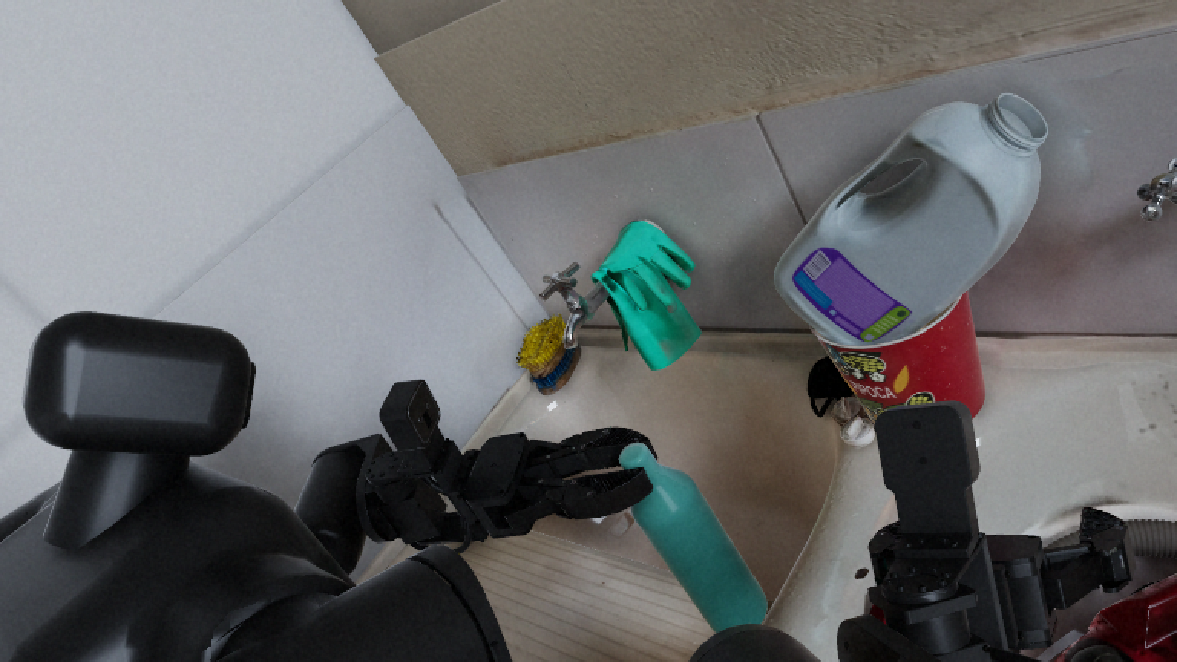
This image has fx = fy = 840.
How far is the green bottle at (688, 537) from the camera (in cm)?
75.5
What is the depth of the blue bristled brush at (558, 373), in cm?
147.4
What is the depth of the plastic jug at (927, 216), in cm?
75.7
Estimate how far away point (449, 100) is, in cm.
119.9
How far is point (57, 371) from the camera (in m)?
0.444
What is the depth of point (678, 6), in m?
0.869
